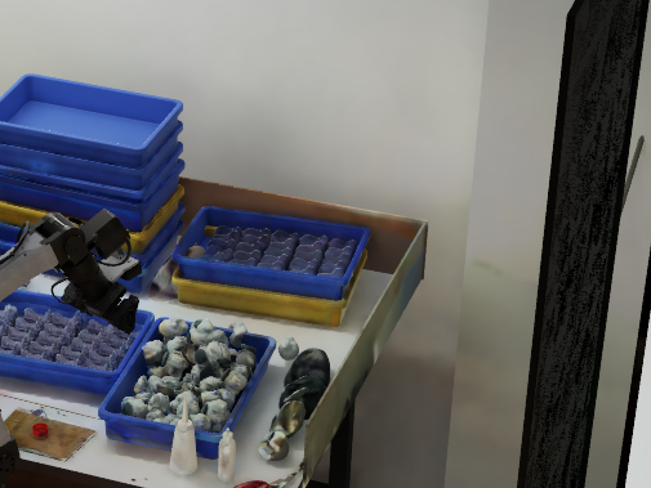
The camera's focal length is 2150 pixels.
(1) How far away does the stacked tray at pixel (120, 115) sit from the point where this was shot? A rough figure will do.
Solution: around 15 feet
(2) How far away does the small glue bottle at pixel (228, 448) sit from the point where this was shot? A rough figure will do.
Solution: around 13 feet
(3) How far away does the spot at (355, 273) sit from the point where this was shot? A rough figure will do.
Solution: around 15 feet
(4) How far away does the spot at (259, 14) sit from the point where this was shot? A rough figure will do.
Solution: around 15 feet
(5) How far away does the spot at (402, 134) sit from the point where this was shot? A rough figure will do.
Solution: around 15 feet
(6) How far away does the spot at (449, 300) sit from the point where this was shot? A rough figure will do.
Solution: around 16 feet
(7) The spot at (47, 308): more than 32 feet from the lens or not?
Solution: nope
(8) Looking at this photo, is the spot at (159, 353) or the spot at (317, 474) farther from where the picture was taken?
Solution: the spot at (317, 474)
